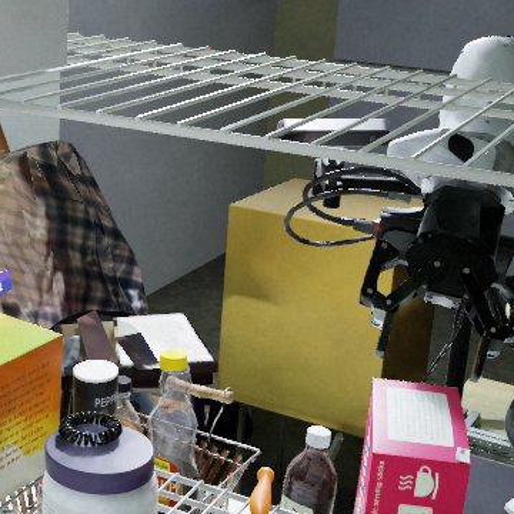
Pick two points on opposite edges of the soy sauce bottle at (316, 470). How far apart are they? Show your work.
Actual size ≈ 6.1 cm
Edges: (288, 466), (336, 473)
Size in the image = √((336 - 288)² + (473 - 466)²) = 49 px
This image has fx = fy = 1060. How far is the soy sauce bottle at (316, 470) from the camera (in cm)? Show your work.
Distance from the camera = focal length · actual size / size in the image = 1060 · 6.1 / 49 = 132.0 cm
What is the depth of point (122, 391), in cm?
143.9
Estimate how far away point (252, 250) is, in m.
2.830
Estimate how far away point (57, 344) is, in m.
0.925
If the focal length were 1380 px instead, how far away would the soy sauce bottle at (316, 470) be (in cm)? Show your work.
Distance from the camera = focal length · actual size / size in the image = 1380 · 6.1 / 49 = 171.8 cm
